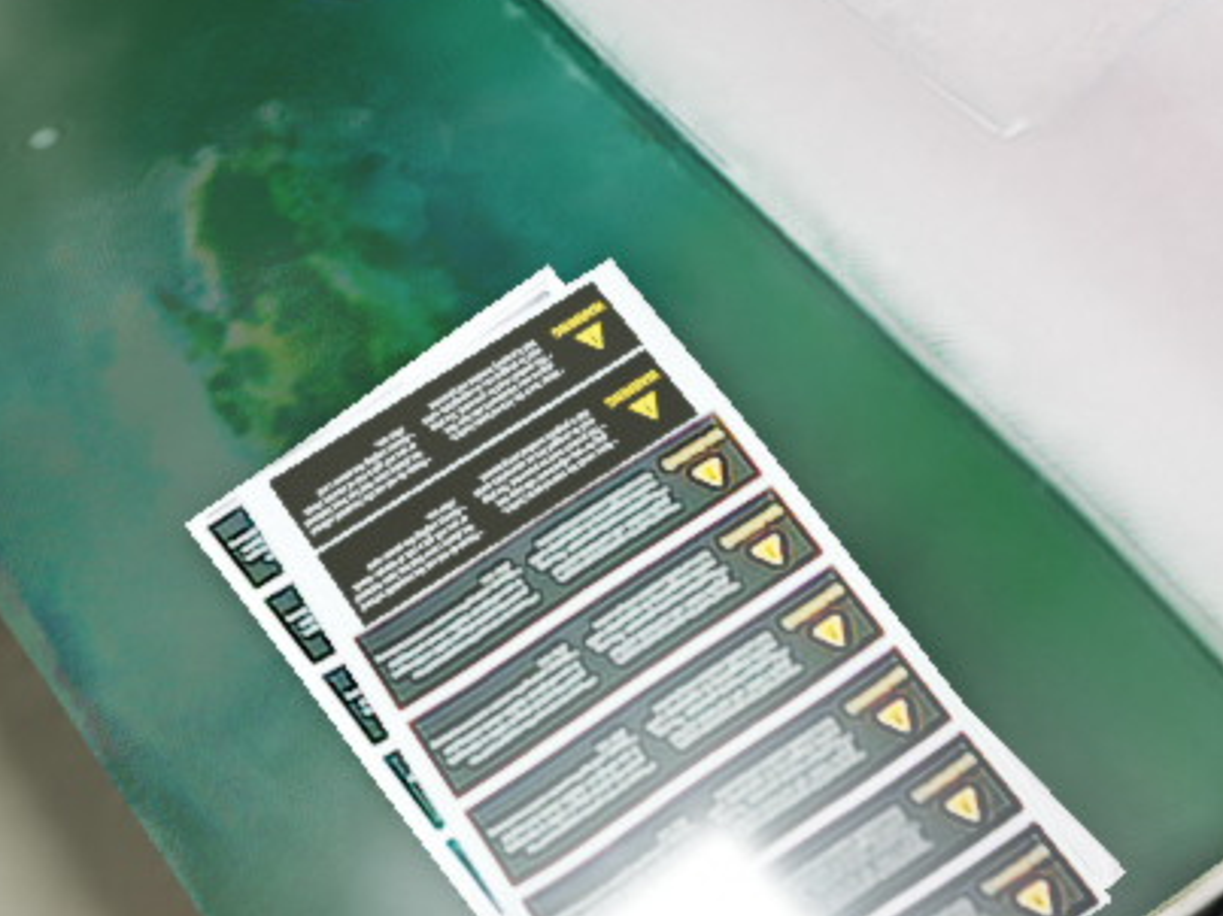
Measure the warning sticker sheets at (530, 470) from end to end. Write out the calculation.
Real span: about 11.0 cm
Endpoints: (340, 591), (673, 379)
Apparent span = sqrt((673 - 340)^2 + (591 - 379)^2) = 395 px
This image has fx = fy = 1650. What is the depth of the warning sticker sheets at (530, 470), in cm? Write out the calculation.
Depth = focal length * real span / apparent span = 1650 * 11.0 / 395 = 45.9 cm
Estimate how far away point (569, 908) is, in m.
0.412
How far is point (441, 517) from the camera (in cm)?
45.0
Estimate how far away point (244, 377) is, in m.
0.478
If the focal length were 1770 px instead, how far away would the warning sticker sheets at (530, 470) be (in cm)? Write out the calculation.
Depth = focal length * real span / apparent span = 1770 * 11.0 / 395 = 49.3 cm
